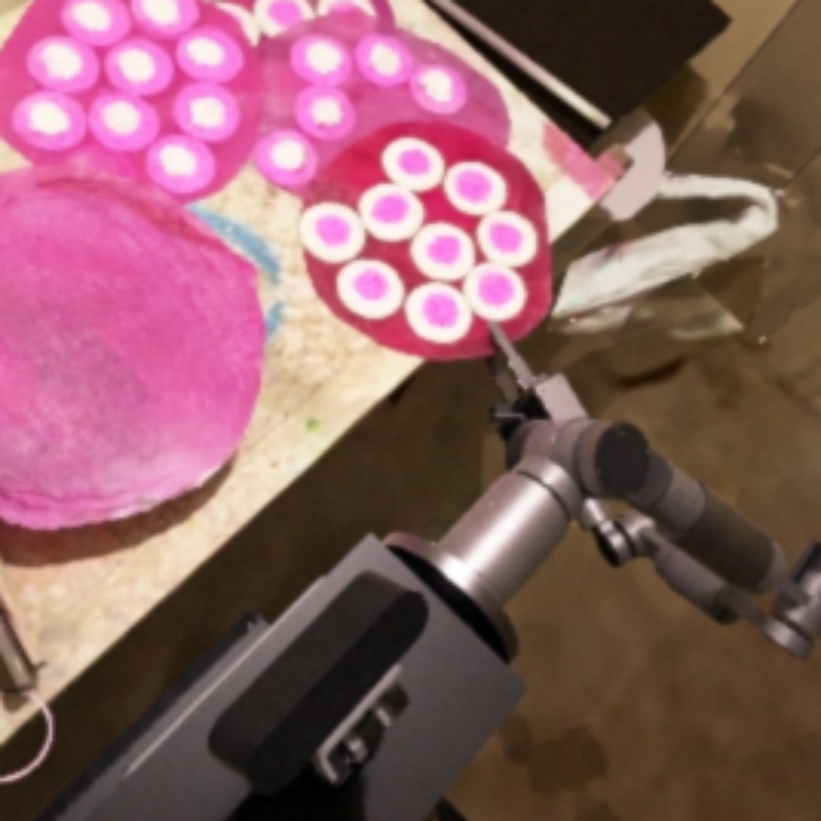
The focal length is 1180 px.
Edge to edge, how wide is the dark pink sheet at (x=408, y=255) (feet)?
1.1ft
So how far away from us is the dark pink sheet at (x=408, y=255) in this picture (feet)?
5.0ft
